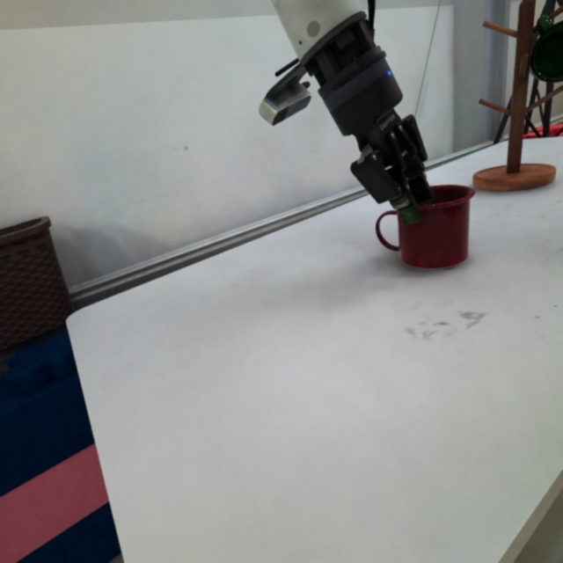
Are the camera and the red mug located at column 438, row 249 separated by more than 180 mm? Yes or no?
Yes.
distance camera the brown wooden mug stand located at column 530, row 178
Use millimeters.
673 mm.
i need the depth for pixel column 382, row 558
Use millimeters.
187 mm.
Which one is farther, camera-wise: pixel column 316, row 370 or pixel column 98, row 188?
Pixel column 98, row 188.
